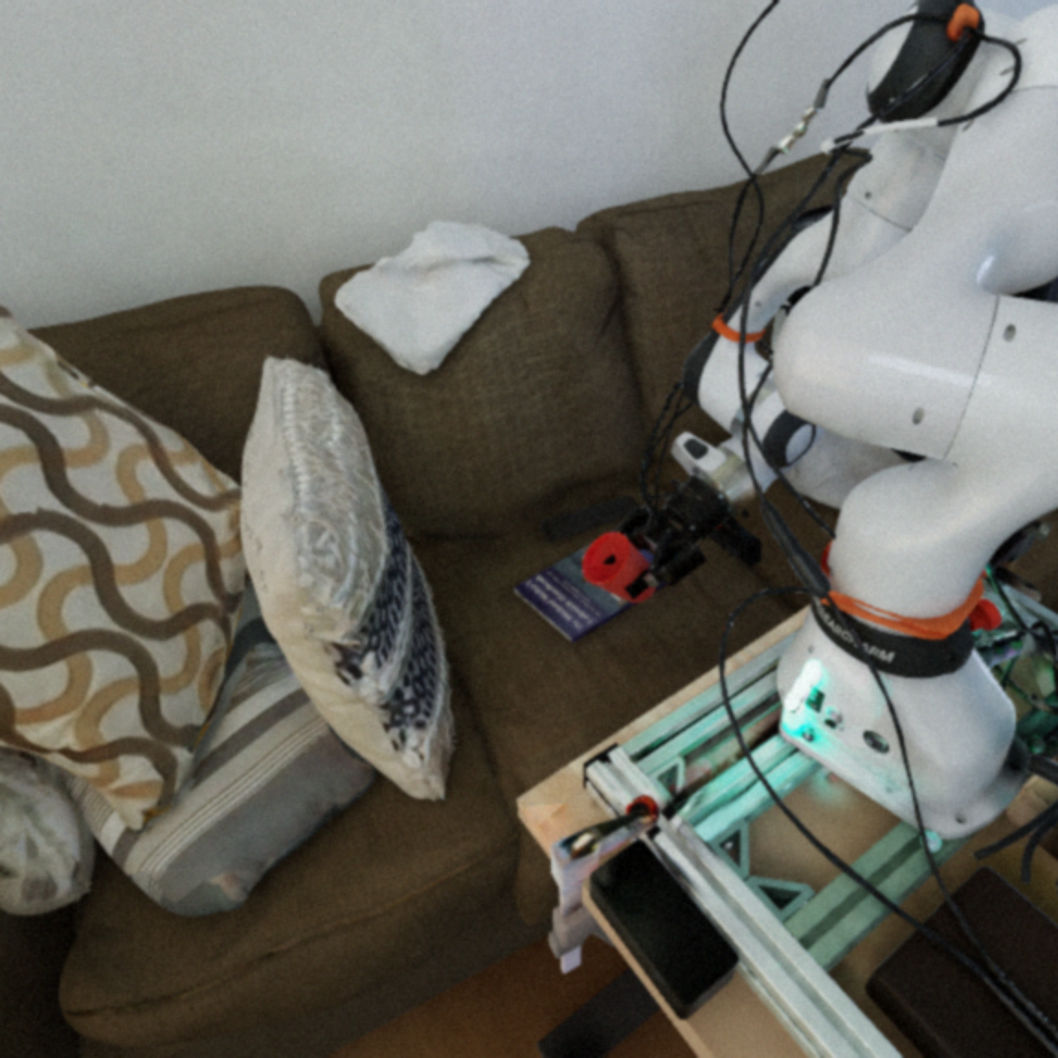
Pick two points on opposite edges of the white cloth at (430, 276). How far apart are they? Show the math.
Actual span ~ 16.9 cm
Endpoints: (403, 251), (477, 319)
Span in the image = sqrt((477 - 403)**2 + (319 - 251)**2) = 100 px
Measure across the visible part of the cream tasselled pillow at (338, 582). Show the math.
Actual span ~ 54.7 cm
Endpoints: (259, 394), (430, 798)
Span in the image = sqrt((430 - 259)**2 + (798 - 394)**2) = 439 px
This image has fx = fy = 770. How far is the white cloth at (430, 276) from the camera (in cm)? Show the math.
Depth = focal length * actual span / span in the image = 770 * 16.9 / 100 = 130.1 cm
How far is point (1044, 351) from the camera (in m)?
0.455
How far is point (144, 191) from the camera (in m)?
1.186
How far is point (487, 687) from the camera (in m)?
1.118
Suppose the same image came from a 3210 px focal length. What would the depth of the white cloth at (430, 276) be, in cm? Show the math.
Depth = focal length * actual span / span in the image = 3210 * 16.9 / 100 = 542.5 cm
